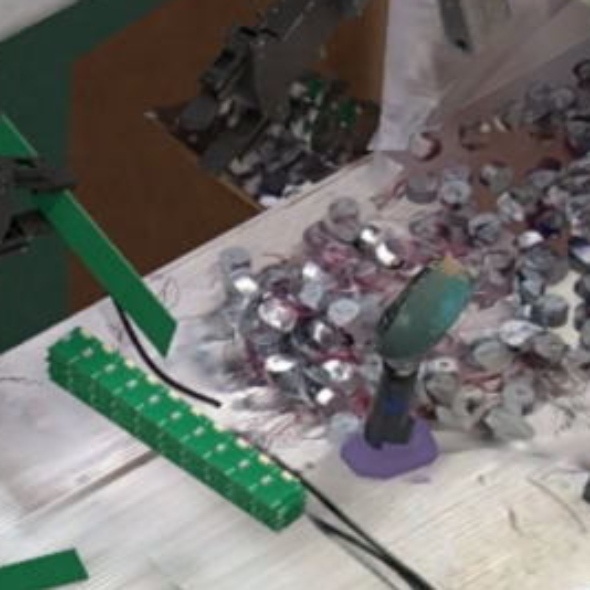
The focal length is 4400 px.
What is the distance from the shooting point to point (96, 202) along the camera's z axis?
3655mm

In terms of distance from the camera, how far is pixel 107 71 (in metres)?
3.625

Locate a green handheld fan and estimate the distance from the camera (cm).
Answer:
(414, 321), 299.2 cm

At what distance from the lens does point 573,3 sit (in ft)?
11.264

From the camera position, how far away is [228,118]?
12.168ft

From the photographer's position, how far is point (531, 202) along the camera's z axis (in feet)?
10.801

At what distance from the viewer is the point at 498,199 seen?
330.4 centimetres

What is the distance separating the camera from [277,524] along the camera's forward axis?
3.059 metres

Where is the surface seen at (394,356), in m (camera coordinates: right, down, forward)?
(0.068, 0.042, 3.019)

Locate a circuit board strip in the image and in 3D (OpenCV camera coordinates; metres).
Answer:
(155, 330), at (-0.090, 0.023, 2.838)

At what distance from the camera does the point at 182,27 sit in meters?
3.682
